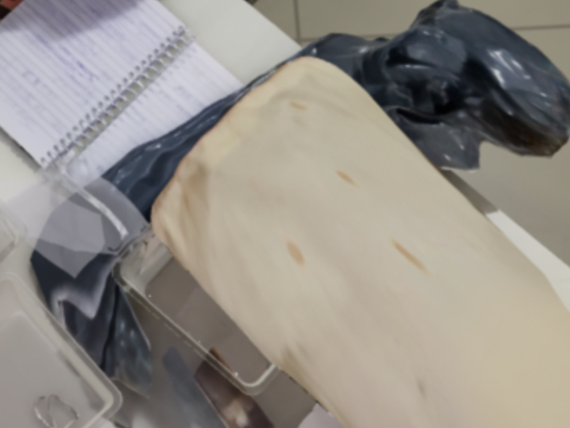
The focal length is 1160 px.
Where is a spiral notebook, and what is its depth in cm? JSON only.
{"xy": [39, 102], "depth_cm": 82.9}
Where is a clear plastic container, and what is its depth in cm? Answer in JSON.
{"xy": [17, 334], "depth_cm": 79.4}
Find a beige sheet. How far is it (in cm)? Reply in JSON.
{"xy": [398, 275], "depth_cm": 66.1}
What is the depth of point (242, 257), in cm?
66.4
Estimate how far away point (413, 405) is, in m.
0.65
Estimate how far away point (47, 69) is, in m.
0.84
